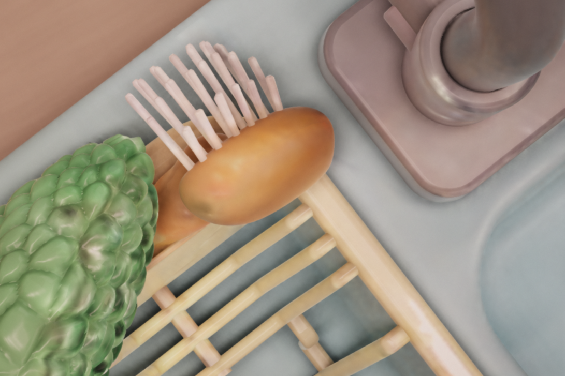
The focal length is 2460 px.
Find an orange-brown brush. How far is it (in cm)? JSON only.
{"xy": [189, 195], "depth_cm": 54.8}
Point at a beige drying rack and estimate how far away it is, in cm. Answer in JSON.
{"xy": [412, 315], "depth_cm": 57.8}
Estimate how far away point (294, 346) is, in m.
0.640
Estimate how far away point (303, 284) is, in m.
0.641
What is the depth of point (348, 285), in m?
0.615
